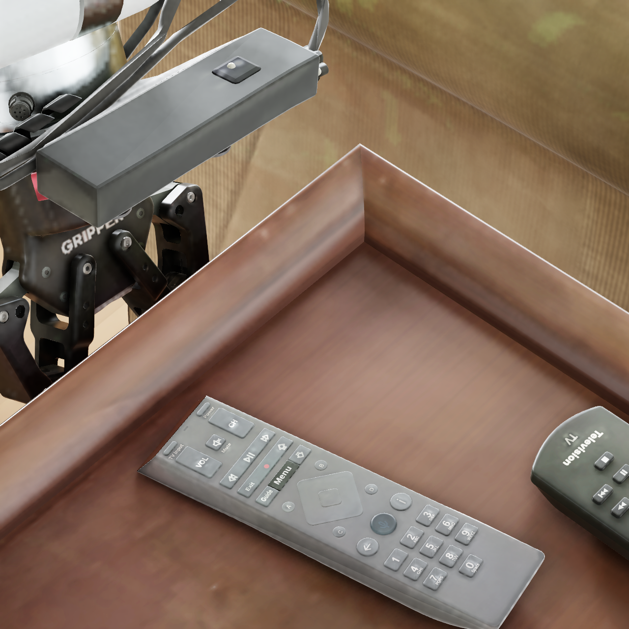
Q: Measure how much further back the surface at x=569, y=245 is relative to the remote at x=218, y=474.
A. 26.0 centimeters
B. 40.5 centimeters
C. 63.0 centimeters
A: B.
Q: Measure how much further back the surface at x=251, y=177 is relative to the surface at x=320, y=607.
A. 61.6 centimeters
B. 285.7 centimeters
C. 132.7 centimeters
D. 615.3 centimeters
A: A.
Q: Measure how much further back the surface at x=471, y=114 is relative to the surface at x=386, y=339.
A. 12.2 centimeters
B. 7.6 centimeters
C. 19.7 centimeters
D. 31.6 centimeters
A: D.
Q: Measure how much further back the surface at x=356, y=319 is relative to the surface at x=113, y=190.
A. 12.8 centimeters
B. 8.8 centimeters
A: A.
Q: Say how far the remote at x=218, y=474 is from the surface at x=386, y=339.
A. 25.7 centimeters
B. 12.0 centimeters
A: B.
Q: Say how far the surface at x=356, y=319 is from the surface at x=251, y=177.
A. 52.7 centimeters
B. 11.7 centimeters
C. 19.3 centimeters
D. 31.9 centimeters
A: A.
